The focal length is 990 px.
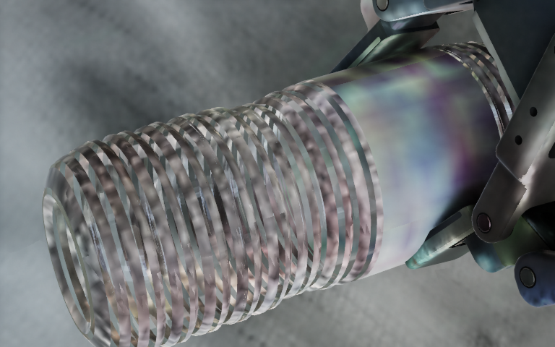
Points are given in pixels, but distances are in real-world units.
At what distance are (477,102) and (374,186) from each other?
0.135 feet

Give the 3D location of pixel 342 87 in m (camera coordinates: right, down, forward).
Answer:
(0.019, -0.025, 0.285)

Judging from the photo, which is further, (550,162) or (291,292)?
(291,292)

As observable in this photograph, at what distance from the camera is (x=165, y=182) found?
10.16 inches

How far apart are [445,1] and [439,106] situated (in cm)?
3.6

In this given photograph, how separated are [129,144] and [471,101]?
3.89 inches

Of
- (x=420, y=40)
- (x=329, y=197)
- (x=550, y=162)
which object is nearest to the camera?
(x=550, y=162)

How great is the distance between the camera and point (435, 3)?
261mm

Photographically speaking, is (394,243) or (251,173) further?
(394,243)

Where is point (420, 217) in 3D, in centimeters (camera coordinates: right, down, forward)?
(4.1, 1.3, 28.3)

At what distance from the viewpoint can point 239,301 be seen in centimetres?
27.4

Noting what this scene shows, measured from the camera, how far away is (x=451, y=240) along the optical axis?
0.927 ft

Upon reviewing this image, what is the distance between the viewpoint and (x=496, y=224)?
0.262m

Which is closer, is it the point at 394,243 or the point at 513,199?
the point at 513,199

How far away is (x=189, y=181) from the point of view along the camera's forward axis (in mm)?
260

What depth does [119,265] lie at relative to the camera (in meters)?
0.253

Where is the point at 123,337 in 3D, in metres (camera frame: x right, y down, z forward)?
(-0.041, 0.044, 0.265)

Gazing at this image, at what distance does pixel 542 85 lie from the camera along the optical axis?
235 mm

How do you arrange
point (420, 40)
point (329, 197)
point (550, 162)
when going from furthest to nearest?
point (420, 40)
point (329, 197)
point (550, 162)

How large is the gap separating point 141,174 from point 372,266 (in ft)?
0.249

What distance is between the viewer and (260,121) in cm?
27.7

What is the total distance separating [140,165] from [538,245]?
0.106 metres
